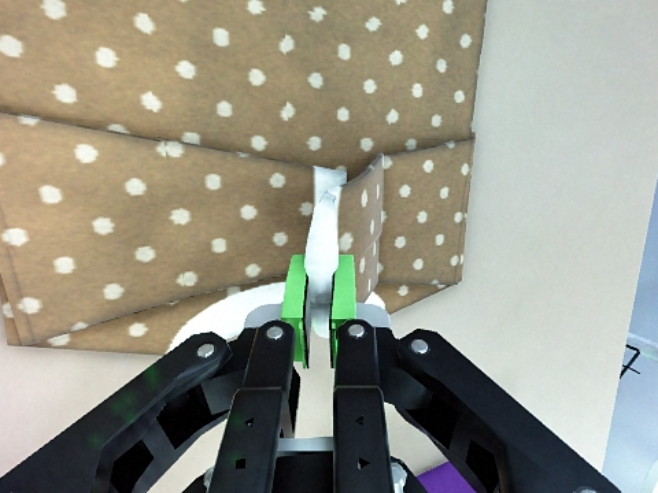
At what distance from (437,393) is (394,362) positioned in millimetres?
15

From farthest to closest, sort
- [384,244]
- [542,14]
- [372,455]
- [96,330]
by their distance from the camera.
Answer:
[542,14]
[384,244]
[96,330]
[372,455]

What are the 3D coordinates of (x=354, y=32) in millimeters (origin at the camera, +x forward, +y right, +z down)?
(225, 16, -129)

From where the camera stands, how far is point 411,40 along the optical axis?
239 mm

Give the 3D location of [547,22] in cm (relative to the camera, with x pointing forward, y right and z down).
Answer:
(28.2, 17.1, -17.4)

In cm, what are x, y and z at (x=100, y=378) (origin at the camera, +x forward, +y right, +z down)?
(22.3, -13.1, 7.6)

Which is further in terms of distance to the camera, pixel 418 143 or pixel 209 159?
pixel 418 143

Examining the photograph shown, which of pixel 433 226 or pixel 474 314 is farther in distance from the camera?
pixel 474 314

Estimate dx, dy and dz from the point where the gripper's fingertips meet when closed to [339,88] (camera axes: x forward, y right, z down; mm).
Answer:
(75, 9, -109)

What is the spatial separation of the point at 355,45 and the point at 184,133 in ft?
0.38

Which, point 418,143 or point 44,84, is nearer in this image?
point 44,84

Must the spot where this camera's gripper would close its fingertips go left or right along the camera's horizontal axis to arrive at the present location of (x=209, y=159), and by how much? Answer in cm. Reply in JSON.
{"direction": "left", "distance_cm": 6.3}

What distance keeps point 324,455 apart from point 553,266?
13.53 inches

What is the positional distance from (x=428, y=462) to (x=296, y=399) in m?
0.29

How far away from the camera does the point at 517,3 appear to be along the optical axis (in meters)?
0.27

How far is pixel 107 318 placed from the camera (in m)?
0.21

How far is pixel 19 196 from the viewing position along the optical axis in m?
0.18

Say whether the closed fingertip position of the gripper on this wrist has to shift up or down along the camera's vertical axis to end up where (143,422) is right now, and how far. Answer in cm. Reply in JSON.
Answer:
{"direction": "down", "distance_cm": 3.1}

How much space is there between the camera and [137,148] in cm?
19.4

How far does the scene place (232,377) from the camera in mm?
107

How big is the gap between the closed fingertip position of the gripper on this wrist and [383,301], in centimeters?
13.4

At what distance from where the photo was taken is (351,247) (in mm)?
180

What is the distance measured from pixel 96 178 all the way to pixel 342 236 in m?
0.13

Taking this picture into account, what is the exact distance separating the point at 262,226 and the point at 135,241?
0.222ft

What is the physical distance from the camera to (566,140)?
31.8cm

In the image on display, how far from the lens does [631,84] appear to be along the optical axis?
0.33 metres

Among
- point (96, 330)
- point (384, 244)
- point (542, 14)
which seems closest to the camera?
point (96, 330)
